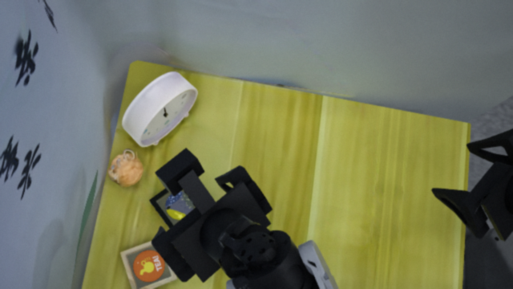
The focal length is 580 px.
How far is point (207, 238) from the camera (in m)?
0.615
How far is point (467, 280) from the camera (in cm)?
143.2
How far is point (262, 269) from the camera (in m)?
0.512
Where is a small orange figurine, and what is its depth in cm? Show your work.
Position in the image: (125, 176)
Endpoints: (113, 182), (137, 158)
Size in the image = √((137 − 113)² + (182 − 158)²) = 34 px
True size ≈ 5.1 cm
Distance = focal length × true size / size in the image = 580 × 5.1 / 34 = 87.0 cm
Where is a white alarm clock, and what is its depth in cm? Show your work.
Position in the image: (146, 123)
Endpoints: (131, 136), (187, 81)
Size in the image = √((187 − 131)² + (136 − 81)²) = 78 px
True size ≈ 11.5 cm
Distance = focal length × true size / size in the image = 580 × 11.5 / 78 = 85.5 cm
